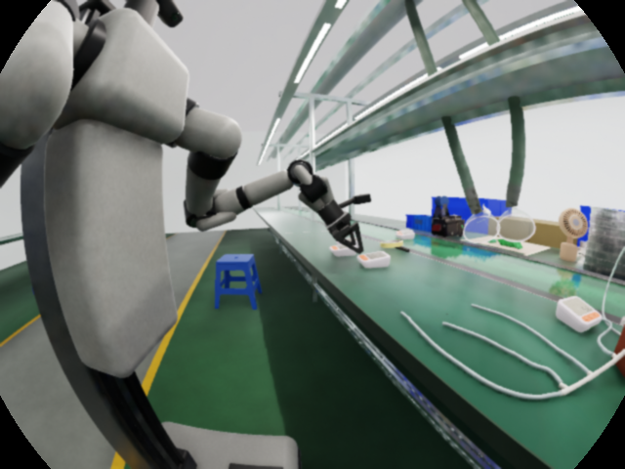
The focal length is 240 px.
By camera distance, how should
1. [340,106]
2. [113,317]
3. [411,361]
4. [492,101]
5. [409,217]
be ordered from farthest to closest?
[340,106] → [409,217] → [492,101] → [411,361] → [113,317]

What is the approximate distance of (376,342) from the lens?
140.3cm

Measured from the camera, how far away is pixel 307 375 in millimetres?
1118

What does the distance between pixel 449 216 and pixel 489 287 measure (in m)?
0.807

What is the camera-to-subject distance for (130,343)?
0.643 ft

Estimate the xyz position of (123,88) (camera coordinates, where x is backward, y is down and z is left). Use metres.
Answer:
(-0.147, -0.136, 0.176)

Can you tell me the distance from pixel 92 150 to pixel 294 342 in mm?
1505

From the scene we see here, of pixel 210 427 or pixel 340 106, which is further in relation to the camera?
pixel 340 106

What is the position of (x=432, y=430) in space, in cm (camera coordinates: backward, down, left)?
(-67.0, 79.6, -48.6)

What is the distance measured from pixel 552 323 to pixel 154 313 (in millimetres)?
586

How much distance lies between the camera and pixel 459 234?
107.7cm

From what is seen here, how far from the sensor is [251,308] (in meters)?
1.936

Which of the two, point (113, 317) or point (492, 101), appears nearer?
point (113, 317)

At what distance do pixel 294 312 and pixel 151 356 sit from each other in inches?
44.69

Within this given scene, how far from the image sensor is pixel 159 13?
21.4 centimetres

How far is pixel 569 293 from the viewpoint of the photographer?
0.310 meters

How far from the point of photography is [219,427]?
0.728 metres

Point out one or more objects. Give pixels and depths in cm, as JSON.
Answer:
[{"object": "white tube", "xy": [509, 393], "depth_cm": 14.1}, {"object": "white digital monitor", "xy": [575, 309], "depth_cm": 20.1}, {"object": "blue bin", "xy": [425, 219], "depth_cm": 131.0}, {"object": "stool", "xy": [237, 262], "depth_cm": 188.8}, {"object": "beige fan", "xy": [576, 230], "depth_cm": 48.9}, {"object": "black machine", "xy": [454, 224], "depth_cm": 106.7}]
